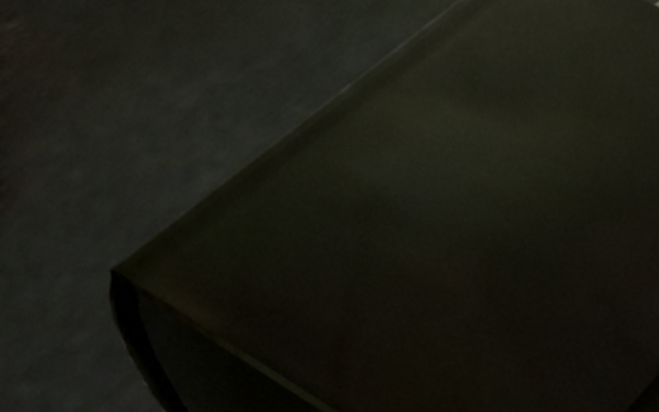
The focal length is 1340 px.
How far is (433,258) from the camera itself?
0.213 meters

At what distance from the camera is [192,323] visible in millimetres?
209

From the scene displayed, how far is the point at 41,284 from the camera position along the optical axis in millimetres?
1511

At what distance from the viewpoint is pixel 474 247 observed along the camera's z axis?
21.5cm

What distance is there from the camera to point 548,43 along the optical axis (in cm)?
25.3

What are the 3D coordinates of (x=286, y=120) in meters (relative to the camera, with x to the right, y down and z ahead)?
(-0.054, -0.108, 1.690)

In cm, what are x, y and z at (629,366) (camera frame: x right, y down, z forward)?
(4.4, 2.3, 19.4)

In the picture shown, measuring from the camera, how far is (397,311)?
0.674ft

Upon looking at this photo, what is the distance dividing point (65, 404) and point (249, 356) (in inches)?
48.07

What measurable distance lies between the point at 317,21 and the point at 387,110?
1.617 metres

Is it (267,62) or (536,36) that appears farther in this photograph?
(267,62)

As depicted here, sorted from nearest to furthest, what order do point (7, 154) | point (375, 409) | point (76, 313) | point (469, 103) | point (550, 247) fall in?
point (375, 409), point (550, 247), point (469, 103), point (76, 313), point (7, 154)

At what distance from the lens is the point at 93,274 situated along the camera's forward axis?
151.7cm

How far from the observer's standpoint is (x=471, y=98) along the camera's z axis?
243 mm

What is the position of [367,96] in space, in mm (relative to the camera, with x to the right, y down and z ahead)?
(7, -20, 246)

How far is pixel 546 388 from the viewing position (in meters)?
0.192

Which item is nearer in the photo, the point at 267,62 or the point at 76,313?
the point at 76,313

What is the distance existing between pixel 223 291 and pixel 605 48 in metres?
0.090

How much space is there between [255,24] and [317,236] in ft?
5.420

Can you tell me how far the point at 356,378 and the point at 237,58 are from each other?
1618 millimetres

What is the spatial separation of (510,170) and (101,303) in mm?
1291

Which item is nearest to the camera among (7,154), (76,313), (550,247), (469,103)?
(550,247)

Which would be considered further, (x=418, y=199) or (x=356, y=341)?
(x=418, y=199)
